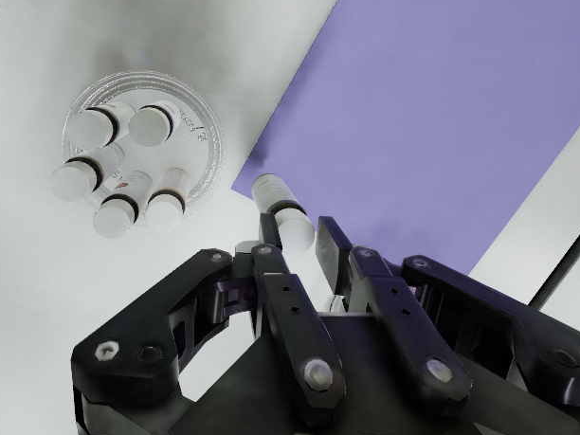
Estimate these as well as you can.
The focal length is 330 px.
Question: Horizontally speaking, is the white bottle at pixel (266, 195) right of the tool tip? (yes/no)
Answer: no

Question: Camera distance of the white bottle at pixel (266, 195)? Roughly is fine.
Answer: 20 centimeters

